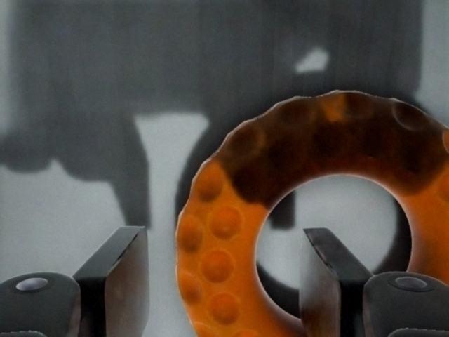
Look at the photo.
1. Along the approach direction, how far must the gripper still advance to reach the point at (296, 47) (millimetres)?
about 27 mm
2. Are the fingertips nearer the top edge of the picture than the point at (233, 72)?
no
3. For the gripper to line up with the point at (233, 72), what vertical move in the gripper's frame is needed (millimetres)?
up 48 mm
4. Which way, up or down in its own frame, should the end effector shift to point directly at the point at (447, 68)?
up
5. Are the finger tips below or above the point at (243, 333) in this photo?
above
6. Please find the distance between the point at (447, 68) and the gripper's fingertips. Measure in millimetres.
about 85 mm
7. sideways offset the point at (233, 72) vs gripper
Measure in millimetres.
right 3 mm
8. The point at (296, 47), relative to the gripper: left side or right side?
right
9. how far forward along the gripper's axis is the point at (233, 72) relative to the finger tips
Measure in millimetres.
about 27 mm
